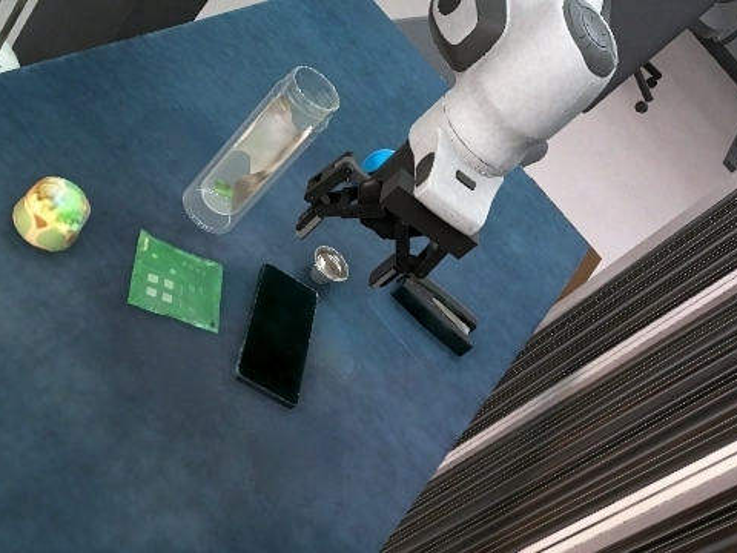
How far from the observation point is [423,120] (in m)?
0.81

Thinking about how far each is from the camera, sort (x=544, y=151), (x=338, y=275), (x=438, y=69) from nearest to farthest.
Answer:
(x=338, y=275) < (x=438, y=69) < (x=544, y=151)

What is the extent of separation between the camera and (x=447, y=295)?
115.0 centimetres

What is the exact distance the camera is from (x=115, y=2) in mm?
1267

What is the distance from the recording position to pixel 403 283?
110.6 cm

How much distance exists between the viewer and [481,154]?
30.73 inches

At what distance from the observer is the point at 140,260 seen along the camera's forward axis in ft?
2.93

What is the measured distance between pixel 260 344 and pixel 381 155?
1.169ft

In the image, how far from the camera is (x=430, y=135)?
0.79 metres

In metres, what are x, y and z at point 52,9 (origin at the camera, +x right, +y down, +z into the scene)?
(-0.454, -0.383, 1.339)

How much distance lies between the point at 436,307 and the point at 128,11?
1.912ft

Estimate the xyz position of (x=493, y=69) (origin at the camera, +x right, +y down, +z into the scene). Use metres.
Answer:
(0.101, -0.166, 0.755)

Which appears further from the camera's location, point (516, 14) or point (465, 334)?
point (465, 334)

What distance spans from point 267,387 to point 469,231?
0.26m

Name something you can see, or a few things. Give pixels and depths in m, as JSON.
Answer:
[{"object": "black stapler", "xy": [447, 309], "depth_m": 1.145}, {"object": "silver strainer", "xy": [332, 261], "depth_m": 1.035}, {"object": "green packet", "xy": [174, 284], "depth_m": 0.899}, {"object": "clear bottle", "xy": [300, 111], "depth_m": 0.867}, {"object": "black smartphone", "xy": [269, 341], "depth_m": 0.934}]

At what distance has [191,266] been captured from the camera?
0.93 meters

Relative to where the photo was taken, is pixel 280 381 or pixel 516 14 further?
pixel 280 381

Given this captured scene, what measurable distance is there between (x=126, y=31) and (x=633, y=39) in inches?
48.81
